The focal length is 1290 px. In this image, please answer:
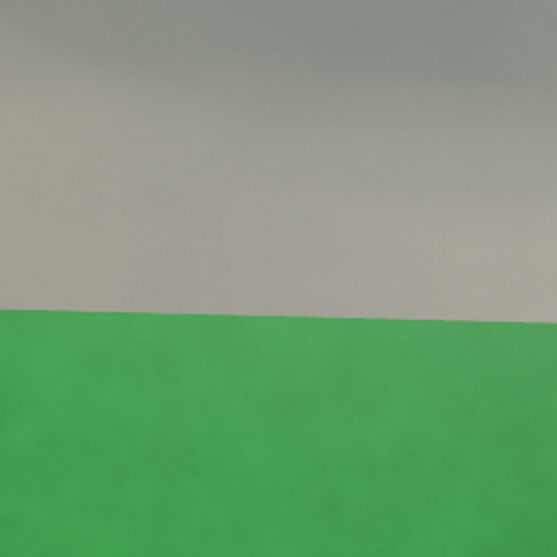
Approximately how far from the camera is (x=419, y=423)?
0.14 m

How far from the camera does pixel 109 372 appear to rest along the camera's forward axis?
136 mm

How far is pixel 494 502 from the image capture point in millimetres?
142

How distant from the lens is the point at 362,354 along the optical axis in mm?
141

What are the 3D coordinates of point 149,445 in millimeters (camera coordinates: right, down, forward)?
(-14, 18, 136)

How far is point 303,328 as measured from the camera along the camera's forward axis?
0.459ft

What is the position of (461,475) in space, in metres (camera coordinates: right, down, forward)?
(0.020, 0.022, 0.142)

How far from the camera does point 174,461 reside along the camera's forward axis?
5.38 inches

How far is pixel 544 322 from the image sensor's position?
5.69 inches

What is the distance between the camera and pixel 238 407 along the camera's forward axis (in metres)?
0.14

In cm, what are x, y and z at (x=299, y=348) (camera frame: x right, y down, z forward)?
(0.2, 0.8, 14.0)

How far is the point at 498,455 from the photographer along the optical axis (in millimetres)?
143
